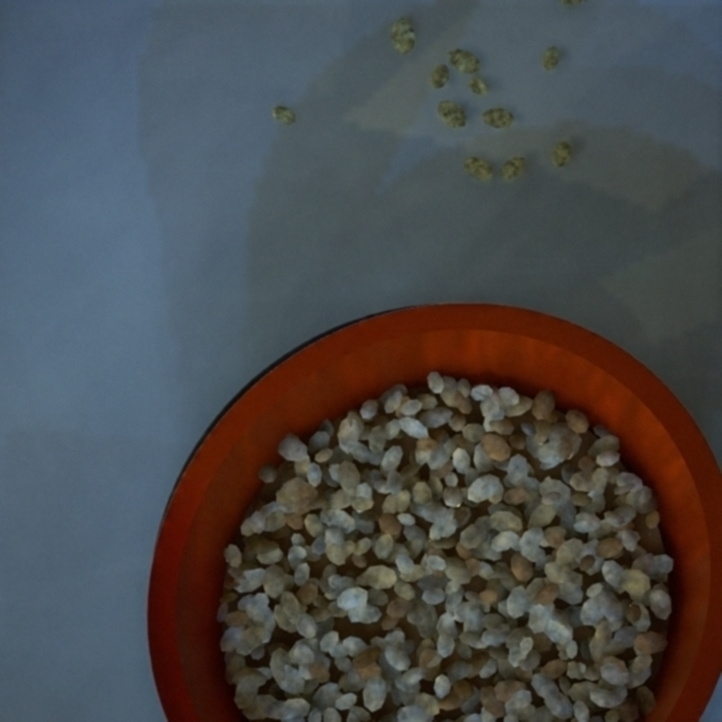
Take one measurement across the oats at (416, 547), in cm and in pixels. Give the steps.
Real size: about 8.9 cm
Endpoints: (224, 547), (663, 547)
Size in pixels = 663 - 224 = 439 px
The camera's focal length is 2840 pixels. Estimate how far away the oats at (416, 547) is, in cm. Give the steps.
Distance = focal length * real size / size in pixels = 2840 * 8.9 / 439 = 57.6 cm
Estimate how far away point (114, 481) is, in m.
0.634
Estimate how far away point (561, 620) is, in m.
0.567
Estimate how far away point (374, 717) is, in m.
0.570
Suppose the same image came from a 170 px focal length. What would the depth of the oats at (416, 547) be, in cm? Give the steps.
Distance = focal length * real size / size in pixels = 170 * 8.9 / 439 = 3.4 cm
